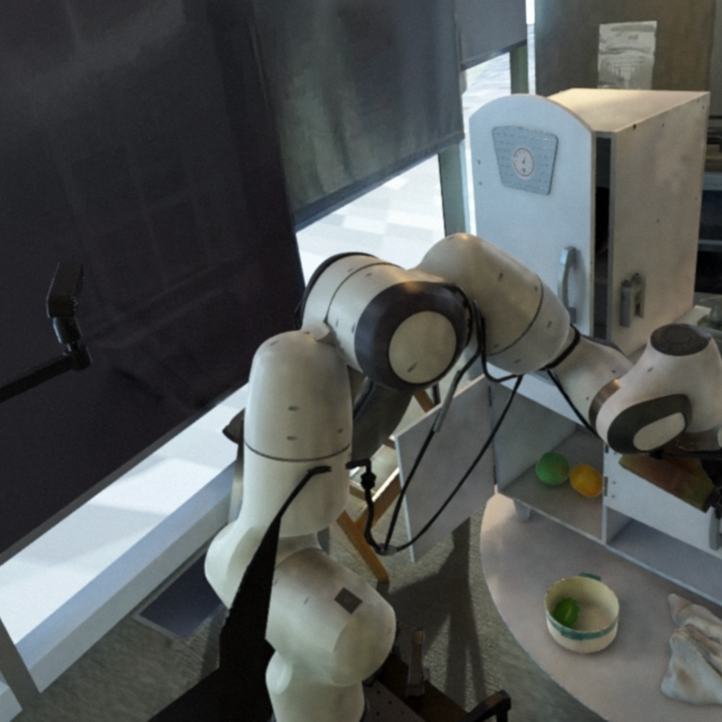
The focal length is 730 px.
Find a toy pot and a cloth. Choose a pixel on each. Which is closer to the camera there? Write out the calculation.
Toy pot: pixel (593, 616), depth ≈ 131.9 cm
Cloth: pixel (707, 670), depth ≈ 113.6 cm
Compare the depths: 113.6 < 131.9
Answer: cloth
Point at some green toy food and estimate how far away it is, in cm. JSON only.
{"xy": [545, 468], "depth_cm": 150.7}
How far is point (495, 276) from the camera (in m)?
0.739
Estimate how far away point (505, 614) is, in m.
1.351
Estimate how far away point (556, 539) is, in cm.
150.3
